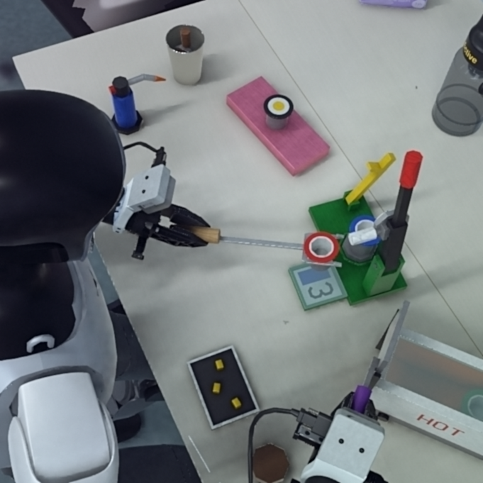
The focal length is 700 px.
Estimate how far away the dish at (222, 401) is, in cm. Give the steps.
Actual size ≈ 9.3 cm
Opposite edges: (210, 353), (236, 421)
Size in pixels = √((236 − 210)² + (421 − 353)²) = 73 px
Depth = focal length × actual size ÷ size in pixels = 700 × 9.3 ÷ 73 = 89.2 cm
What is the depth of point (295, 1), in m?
1.23
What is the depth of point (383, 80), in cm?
114.7
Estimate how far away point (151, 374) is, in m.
1.19
